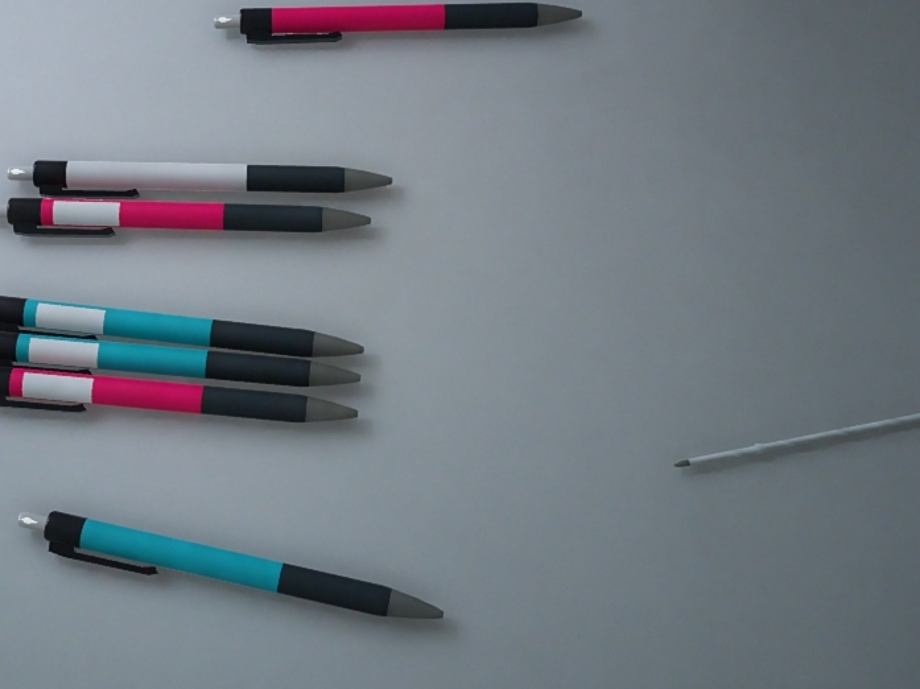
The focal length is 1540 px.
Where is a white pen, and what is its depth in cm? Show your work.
Position in the image: (165, 173)
Opposite edges: (10, 179), (392, 179)
Span in pixels = 392 - 10 = 382 px
True span ≈ 14.1 cm
Distance from the camera = focal length · true span / span in pixels = 1540 · 14.1 / 382 = 56.8 cm
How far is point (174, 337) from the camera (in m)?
0.535
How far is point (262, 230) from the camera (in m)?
0.556
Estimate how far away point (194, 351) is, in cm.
53.0
